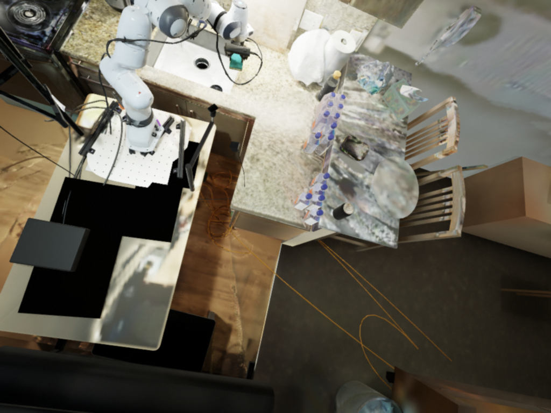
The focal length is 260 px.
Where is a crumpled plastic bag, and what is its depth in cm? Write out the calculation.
Position in the image: (375, 76)
Edge pixels: (361, 63), (387, 84)
Apparent size = √((387 − 361)² + (84 − 63)²) = 33 px
Physical size ≈ 20.4 cm
Depth = focal length × physical size / apparent size = 260 × 20.4 / 33 = 160.7 cm
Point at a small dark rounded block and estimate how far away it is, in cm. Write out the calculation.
Position in the image: (357, 145)
Edge pixels: (343, 140), (366, 155)
Apparent size = √((366 − 343)² + (155 − 140)²) = 27 px
Physical size ≈ 15.2 cm
Depth = focal length × physical size / apparent size = 260 × 15.2 / 27 = 146.4 cm
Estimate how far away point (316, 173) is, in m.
1.584
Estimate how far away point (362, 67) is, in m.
1.604
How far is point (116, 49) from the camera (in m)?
0.973
